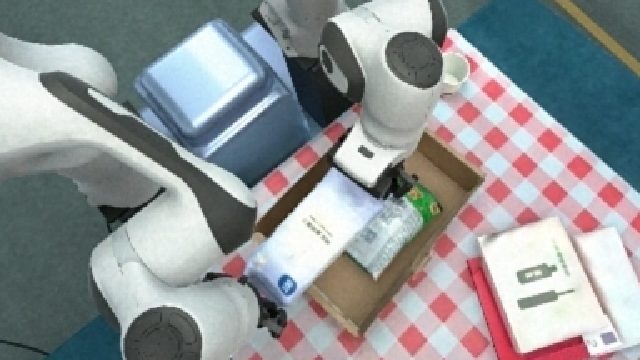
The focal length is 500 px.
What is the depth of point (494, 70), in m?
1.13
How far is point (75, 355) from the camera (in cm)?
91.0
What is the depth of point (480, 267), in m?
0.96
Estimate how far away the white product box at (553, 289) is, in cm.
93.4
